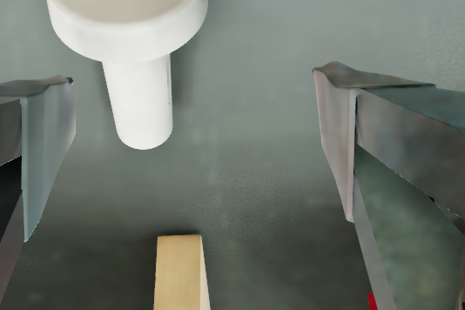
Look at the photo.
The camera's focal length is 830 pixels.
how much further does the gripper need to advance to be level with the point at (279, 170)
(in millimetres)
It's 54 millimetres.
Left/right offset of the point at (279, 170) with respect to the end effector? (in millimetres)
21 millimetres right, more or less.
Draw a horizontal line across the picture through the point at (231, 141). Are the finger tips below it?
No.
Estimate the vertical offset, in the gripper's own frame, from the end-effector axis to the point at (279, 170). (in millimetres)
Nudge it 54 millimetres down.
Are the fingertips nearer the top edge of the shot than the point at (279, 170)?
Yes.
